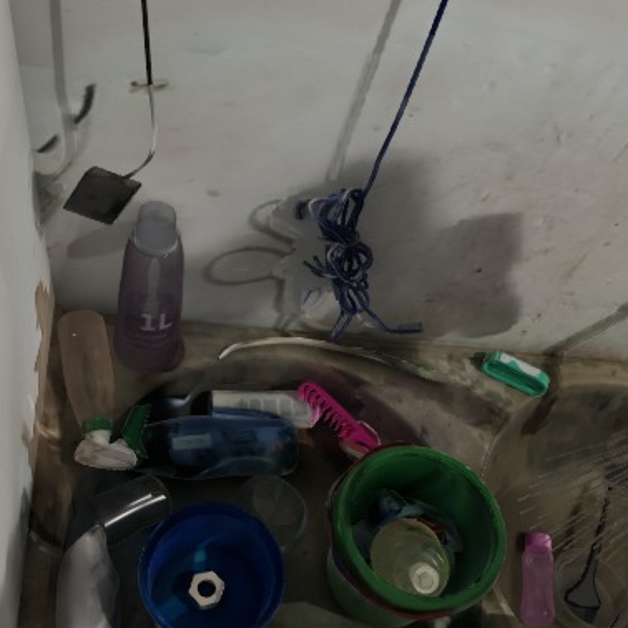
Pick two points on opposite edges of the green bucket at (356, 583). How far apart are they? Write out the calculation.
True size ~ 20.8 cm
Opposite edges: (392, 442), (431, 619)
Apparent size = sqrt((431 - 392)**2 + (619 - 442)**2) = 181 px
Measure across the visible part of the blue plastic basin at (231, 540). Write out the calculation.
True size ~ 16.3 cm
Opposite edges: (150, 616), (272, 535)
Apparent size = sqrt((272 - 150)**2 + (616 - 535)**2) = 146 px
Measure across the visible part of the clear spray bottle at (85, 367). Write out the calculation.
True size ~ 5.9 cm
Opposite edges: (63, 371), (111, 363)
Apparent size = sqrt((111 - 63)**2 + (371 - 363)**2) = 49 px
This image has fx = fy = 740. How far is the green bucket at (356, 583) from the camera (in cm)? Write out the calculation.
Distance from the camera = focal length * true size / apparent size = 740 * 20.8 / 181 = 85.0 cm
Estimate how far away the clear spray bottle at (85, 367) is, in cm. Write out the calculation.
Distance from the camera = focal length * true size / apparent size = 740 * 5.9 / 49 = 89.1 cm
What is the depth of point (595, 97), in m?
0.75
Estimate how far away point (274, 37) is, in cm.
67.8
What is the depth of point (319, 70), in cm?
71.0
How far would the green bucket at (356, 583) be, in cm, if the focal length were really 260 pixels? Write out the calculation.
Distance from the camera = focal length * true size / apparent size = 260 * 20.8 / 181 = 29.9 cm
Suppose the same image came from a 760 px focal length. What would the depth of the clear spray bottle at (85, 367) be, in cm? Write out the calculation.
Distance from the camera = focal length * true size / apparent size = 760 * 5.9 / 49 = 91.5 cm
